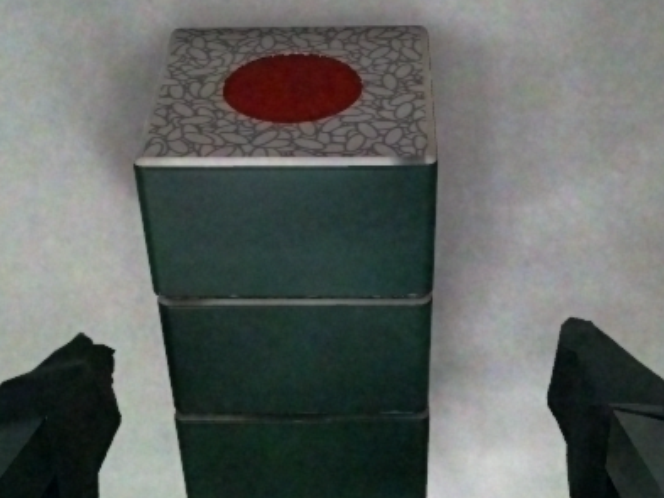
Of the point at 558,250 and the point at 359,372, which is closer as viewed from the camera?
the point at 359,372

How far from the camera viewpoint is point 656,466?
13.2 cm

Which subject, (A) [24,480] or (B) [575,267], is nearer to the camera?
(A) [24,480]

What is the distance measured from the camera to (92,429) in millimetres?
165

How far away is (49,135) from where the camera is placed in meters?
0.18

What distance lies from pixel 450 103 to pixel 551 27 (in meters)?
0.02

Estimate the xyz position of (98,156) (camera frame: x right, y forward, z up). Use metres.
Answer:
(-0.037, 0.186, 0.015)

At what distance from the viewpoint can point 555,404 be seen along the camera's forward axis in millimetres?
170

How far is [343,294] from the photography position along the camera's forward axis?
15.5 centimetres

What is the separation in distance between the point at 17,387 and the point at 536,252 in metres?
0.09

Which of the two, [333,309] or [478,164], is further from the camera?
[478,164]

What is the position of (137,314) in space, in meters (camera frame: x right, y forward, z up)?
(-0.034, 0.207, -0.012)

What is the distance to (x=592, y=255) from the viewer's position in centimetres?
19.7

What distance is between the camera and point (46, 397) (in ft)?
0.50

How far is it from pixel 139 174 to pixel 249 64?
27 millimetres

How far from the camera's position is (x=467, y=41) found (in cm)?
17.2

